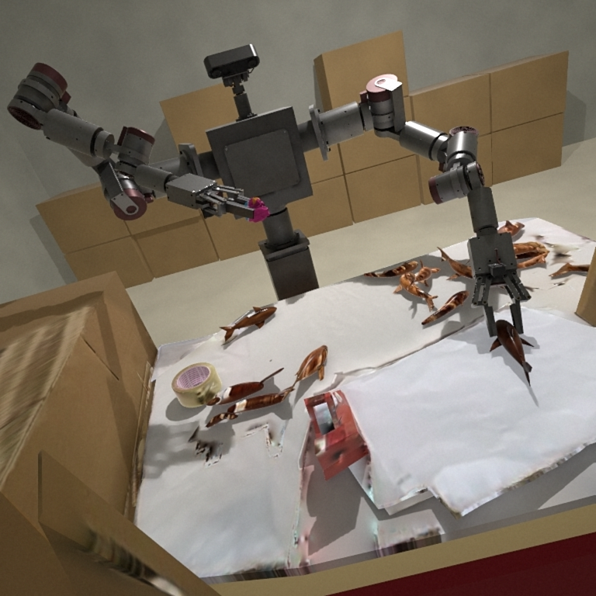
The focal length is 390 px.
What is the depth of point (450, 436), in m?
0.640
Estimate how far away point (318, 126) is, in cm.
121.1
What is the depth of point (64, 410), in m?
0.635
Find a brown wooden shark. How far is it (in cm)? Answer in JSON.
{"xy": [258, 314], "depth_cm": 113.7}
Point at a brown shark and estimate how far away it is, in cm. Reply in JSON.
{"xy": [414, 265], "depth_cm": 118.0}
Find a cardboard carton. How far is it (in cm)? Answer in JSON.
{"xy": [91, 303], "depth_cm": 89.3}
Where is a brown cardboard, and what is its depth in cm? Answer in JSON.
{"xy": [17, 393], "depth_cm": 61.9}
